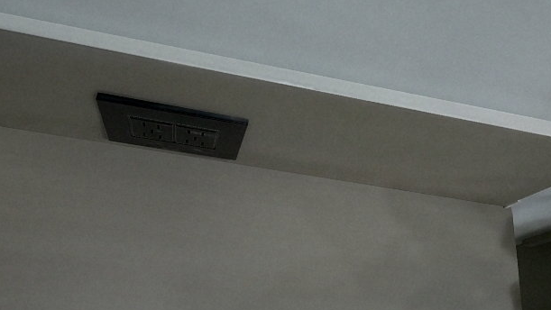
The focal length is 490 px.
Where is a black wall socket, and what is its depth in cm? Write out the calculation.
Position in the image: (233, 131)
Endpoints: (101, 116), (242, 141)
Apparent size = √((242 - 101)² + (141 - 116)²) = 143 px
Physical size ≈ 12.1 cm
Distance from the camera = focal length · physical size / apparent size = 490 · 12.1 / 143 = 41.5 cm
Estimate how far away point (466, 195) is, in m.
0.551
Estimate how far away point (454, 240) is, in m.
0.545
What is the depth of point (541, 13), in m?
0.284
